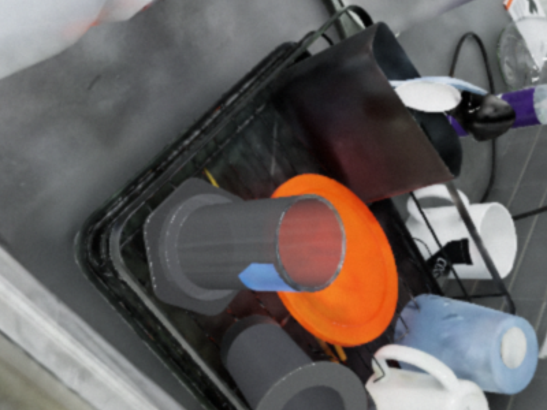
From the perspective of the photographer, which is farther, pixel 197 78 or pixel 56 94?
pixel 197 78

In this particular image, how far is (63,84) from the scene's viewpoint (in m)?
0.494

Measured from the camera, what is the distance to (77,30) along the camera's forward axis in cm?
23.8

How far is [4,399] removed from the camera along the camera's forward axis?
0.569 meters

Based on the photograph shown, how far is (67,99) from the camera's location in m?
0.495

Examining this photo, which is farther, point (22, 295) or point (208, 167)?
point (208, 167)

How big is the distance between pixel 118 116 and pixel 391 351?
317 millimetres

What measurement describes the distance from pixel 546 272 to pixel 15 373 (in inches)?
21.91

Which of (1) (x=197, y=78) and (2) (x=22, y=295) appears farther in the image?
(1) (x=197, y=78)

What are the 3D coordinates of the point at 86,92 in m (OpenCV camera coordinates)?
(-0.142, -0.087, 0.506)

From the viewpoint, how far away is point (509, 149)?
3.046 feet

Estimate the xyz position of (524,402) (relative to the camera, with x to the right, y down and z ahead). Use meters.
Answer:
(0.249, 0.196, 0.615)

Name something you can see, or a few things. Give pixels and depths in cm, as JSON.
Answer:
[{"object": "cutlery holder", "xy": [383, 138], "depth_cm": 54.3}, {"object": "dark grey hollow cylinder", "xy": [237, 242], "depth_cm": 41.6}, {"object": "dark grey flanged cylinder", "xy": [311, 409], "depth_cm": 46.3}, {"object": "black dish rack", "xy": [114, 246], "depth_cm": 37.7}, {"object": "clear container", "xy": [539, 62], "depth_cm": 88.8}]

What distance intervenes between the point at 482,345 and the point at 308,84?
0.923ft

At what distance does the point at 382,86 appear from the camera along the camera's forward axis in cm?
50.2

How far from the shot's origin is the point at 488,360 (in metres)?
0.559

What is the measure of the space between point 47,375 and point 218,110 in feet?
0.779

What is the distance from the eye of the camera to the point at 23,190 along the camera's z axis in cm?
47.0
